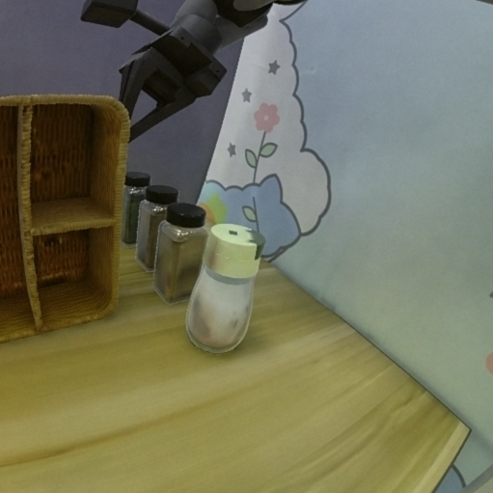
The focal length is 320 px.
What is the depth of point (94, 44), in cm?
37.7
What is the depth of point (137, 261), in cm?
43.4
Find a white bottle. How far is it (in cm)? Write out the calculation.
Location: (215, 322)
Endpoints: (189, 303), (249, 317)
Size in pixels = √((249 - 189)² + (317 - 303)²) = 62 px
True size ≈ 5.7 cm
Distance from the camera = focal length × true size / size in pixels = 320 × 5.7 / 62 = 29.4 cm
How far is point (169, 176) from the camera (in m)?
0.57
